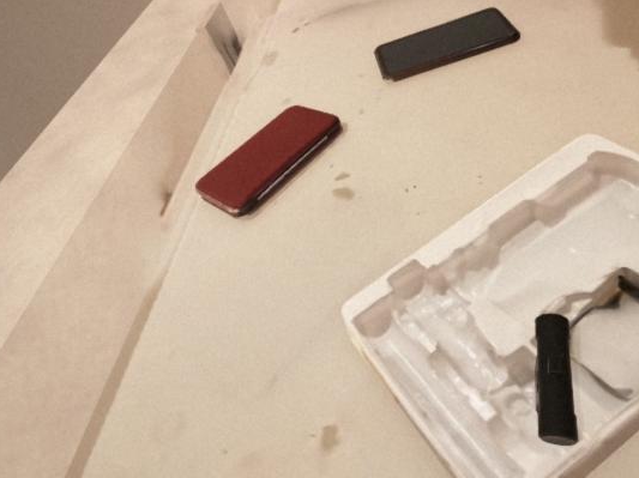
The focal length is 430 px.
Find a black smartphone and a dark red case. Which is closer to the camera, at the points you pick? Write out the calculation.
Black smartphone: at (435, 43), depth ≈ 51.4 cm
Dark red case: at (271, 163), depth ≈ 43.4 cm
Depths: 43.4 < 51.4
Closer: dark red case
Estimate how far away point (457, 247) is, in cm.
29.4
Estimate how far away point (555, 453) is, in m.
0.21
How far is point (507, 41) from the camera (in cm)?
48.5
